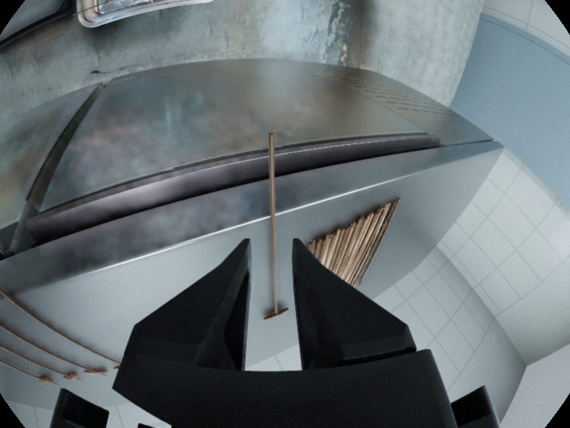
**Question:** I want to know how far point 163,121 is from the camera. (Unit: cm) Tell me briefly.
**Answer:** I'd say 25.1 centimetres.

**Question:** hey which is further back, point 228,41 or the skewer at 273,240
Tell me briefly.
**Answer:** Point 228,41 sits farther back.

**Question:** Kindly provide the distance between point 339,162 and the skewer at 273,240. (Unit: cm) Tell me briefly.
**Answer:** Close to 11.4 centimetres.

**Question:** Tell me the distance from the camera to point 386,244. (Unit: cm) Tell me briefly.
**Answer:** Looks like 36.6 centimetres.

**Question:** Estimate the distance from the camera to point 238,182. (Unit: cm) Tell me briefly.
**Answer:** Around 18.6 centimetres.

**Question:** Point 395,11 and point 339,162: which is further from the camera? Tell me briefly.
**Answer:** Point 395,11 sits farther back.

**Question:** Distance of point 395,11 relative to point 238,182 (cm)? Tell me briefly.
**Answer:** My estimate is 135.2 centimetres.

**Question:** Estimate the camera's range to point 136,27. (Unit: cm) Tell me briefly.
**Answer:** About 46.4 centimetres.

